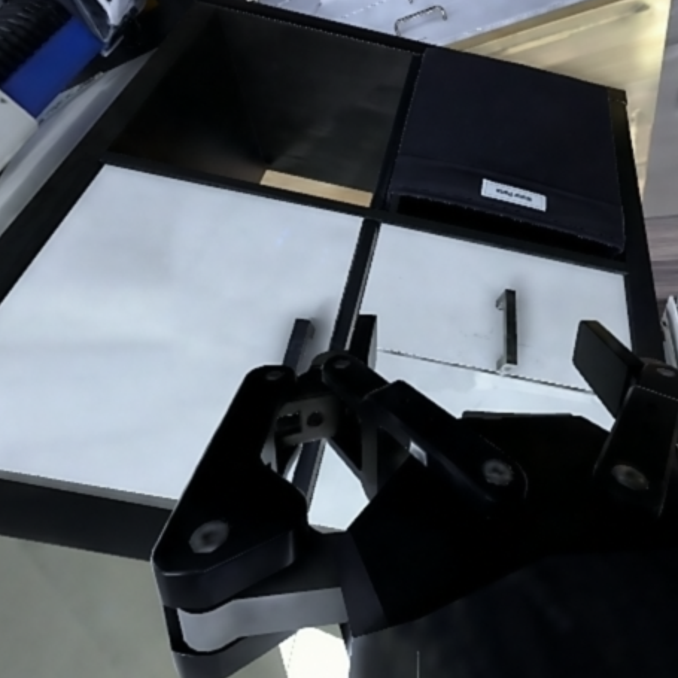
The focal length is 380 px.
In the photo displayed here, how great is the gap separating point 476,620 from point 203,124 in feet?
2.57

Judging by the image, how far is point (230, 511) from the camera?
77 mm

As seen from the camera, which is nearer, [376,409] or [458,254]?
[376,409]

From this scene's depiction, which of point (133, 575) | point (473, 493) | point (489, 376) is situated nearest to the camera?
point (473, 493)

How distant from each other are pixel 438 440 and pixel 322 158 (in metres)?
0.91

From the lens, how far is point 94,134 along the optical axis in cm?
51.6

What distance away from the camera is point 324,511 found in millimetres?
376

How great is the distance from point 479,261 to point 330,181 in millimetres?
619

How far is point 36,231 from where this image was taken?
0.47m

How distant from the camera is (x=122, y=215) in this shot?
0.48m

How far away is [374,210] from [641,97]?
1.849 feet

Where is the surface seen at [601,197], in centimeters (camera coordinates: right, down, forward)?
(36.7, -19.6, 42.2)

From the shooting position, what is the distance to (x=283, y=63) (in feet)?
2.14

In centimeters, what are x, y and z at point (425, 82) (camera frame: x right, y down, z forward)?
(13.9, -39.6, 49.6)

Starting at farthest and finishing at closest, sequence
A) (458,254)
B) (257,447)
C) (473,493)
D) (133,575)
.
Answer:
(133,575) → (458,254) → (257,447) → (473,493)

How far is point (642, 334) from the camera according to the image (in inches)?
15.25

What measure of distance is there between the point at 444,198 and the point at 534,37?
0.37m

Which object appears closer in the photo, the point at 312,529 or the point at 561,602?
the point at 561,602

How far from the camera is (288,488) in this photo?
3.16 inches

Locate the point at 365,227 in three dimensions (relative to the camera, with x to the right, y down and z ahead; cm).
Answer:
(4.5, -14.7, 45.6)

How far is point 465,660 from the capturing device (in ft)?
0.13

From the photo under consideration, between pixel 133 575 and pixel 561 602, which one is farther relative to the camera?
pixel 133 575
